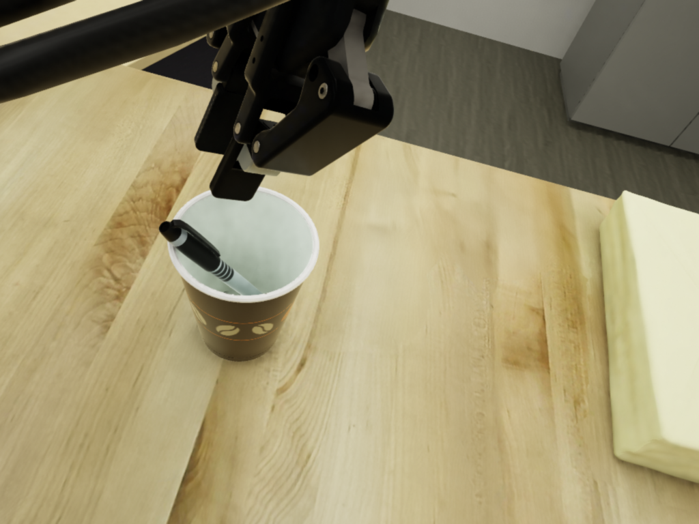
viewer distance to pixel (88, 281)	400 mm
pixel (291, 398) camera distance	376 mm
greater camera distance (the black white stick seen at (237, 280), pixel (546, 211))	pixel (546, 211)
